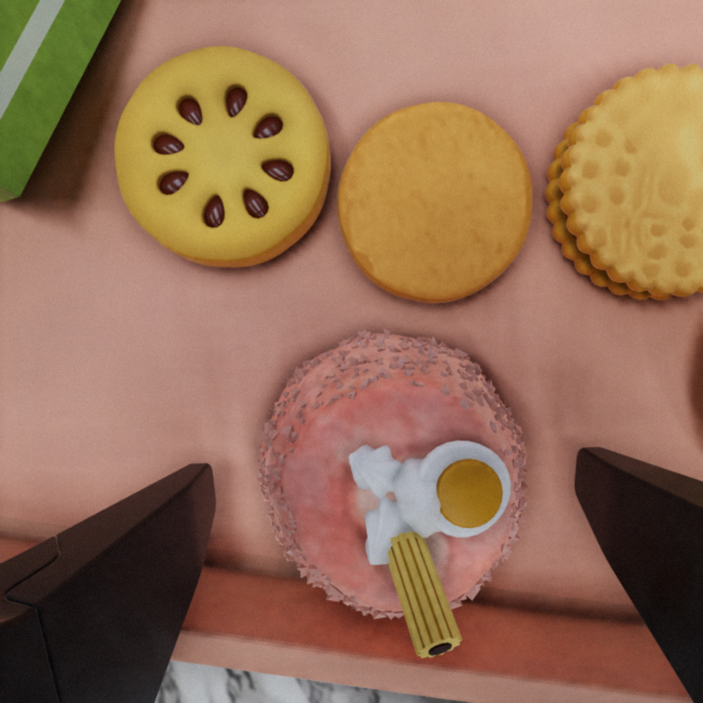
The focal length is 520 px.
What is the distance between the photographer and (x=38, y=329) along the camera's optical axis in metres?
0.120

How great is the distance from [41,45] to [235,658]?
12.3cm

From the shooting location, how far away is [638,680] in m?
0.102

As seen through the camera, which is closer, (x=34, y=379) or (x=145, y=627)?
(x=145, y=627)

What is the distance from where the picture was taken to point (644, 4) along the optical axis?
119 millimetres

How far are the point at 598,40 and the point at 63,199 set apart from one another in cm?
12.8

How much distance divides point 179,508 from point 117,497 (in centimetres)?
4.3

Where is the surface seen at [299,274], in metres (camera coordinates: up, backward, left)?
(0.018, -0.120, 0.012)

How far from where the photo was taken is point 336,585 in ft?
0.301

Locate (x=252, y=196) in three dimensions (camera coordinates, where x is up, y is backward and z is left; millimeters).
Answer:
(32, -109, 21)

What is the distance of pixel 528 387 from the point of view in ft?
0.394

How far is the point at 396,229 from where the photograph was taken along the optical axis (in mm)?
112

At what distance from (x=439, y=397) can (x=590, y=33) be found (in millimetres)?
94

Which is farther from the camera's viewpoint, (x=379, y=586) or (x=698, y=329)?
(x=698, y=329)

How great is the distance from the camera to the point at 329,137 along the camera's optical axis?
0.391 ft

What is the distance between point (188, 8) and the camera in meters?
0.119

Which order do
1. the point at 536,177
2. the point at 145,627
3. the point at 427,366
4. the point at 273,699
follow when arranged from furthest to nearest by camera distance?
the point at 273,699
the point at 536,177
the point at 427,366
the point at 145,627
